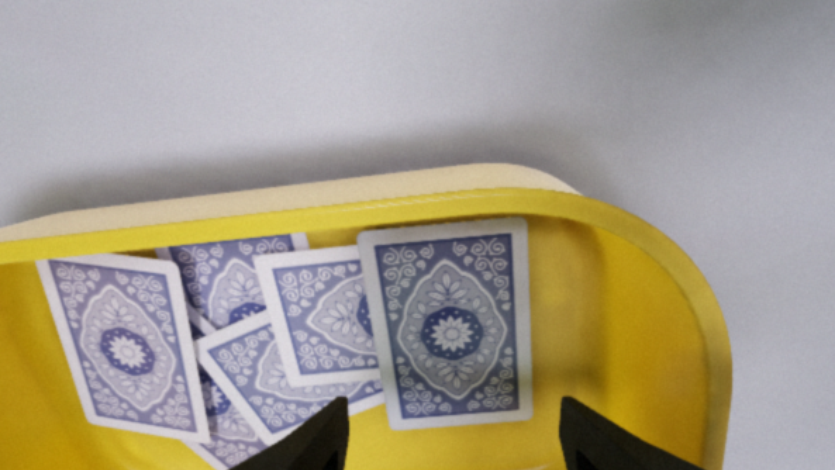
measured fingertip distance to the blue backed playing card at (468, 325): 33mm
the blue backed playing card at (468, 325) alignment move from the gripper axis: 6mm right and 13mm up
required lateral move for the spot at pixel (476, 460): Right
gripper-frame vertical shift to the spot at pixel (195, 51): 107mm up
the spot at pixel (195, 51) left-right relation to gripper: Left
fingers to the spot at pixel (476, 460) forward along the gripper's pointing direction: 44mm
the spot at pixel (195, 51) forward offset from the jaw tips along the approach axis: 31mm
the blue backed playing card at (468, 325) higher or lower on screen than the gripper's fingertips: Higher
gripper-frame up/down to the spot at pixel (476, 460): 59mm down
